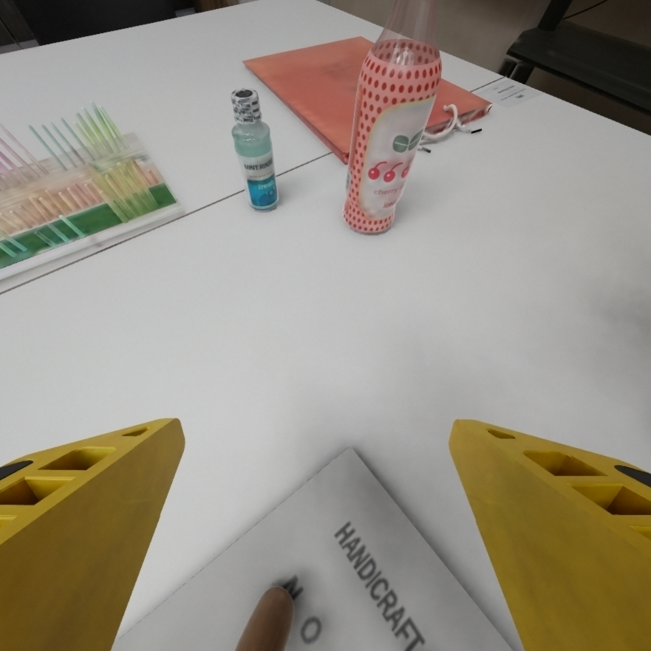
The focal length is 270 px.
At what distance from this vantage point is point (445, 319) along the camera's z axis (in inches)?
10.84

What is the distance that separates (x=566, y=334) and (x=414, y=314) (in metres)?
0.145

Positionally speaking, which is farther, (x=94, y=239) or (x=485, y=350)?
(x=94, y=239)

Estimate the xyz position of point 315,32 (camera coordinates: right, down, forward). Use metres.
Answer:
(-0.030, -0.722, 0.633)

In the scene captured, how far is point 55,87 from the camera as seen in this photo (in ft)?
1.532

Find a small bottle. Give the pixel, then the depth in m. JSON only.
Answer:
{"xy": [261, 188], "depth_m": 0.304}

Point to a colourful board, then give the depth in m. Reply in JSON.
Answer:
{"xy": [93, 205], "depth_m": 0.315}

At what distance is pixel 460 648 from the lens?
0.161 metres

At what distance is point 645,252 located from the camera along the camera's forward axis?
332 millimetres

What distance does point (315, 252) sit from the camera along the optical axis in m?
0.307

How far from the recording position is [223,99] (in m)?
0.466

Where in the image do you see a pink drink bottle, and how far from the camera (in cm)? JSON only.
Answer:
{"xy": [408, 43], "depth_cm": 18.0}

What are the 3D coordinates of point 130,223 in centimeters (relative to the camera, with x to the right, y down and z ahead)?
(-23.9, -12.4, 30.4)

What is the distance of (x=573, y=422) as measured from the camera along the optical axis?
0.237 meters

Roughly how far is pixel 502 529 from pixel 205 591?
0.616ft

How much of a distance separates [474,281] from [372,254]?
0.113 m

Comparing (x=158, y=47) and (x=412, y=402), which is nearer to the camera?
(x=412, y=402)

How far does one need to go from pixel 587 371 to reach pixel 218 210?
0.428 m

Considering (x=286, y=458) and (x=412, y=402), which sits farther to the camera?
(x=412, y=402)

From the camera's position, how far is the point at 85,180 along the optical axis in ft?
1.102
